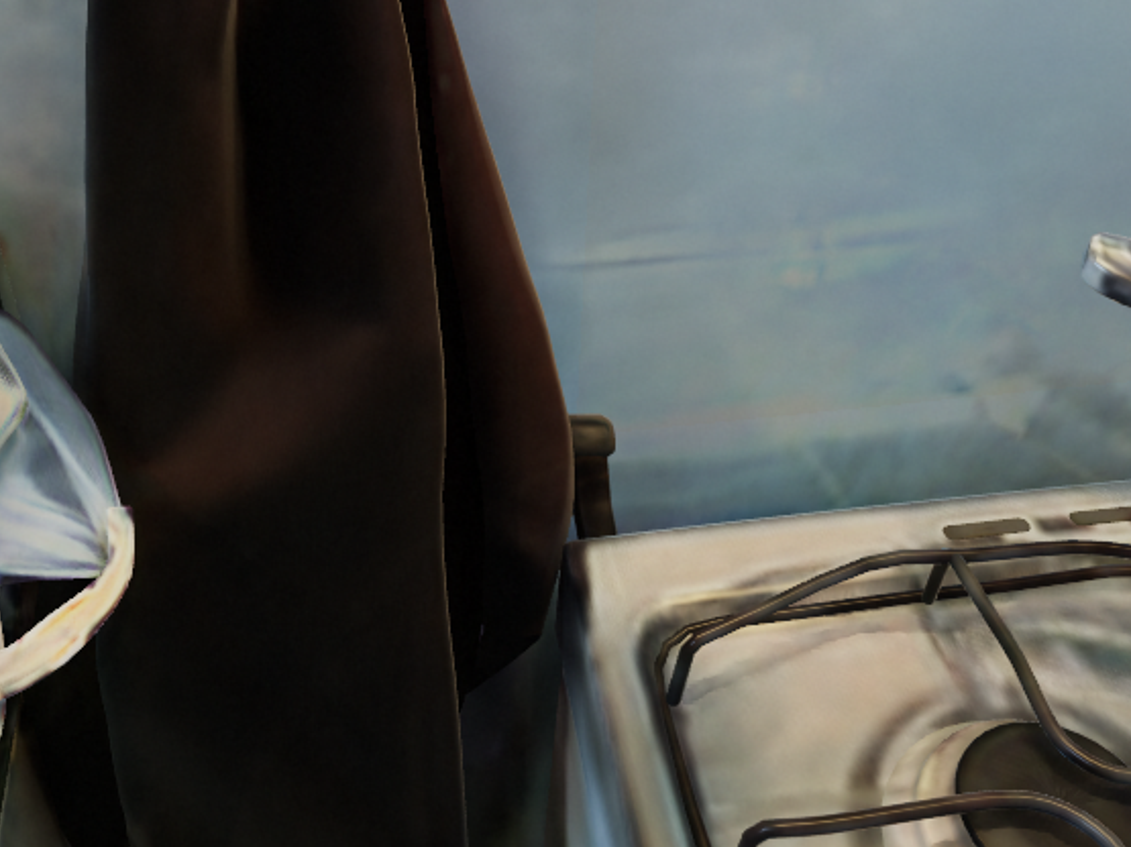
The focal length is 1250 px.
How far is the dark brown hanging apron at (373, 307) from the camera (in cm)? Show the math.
Real span ~ 15.1 cm
Opposite edges: (77, 311), (541, 305)
Span in pixels = sqrt((541 - 77)**2 + (311 - 305)**2) = 464 px
Depth = focal length * real span / span in pixels = 1250 * 15.1 / 464 = 40.7 cm
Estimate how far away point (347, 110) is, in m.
0.372
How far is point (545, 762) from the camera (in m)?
0.733
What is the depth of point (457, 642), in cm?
56.1
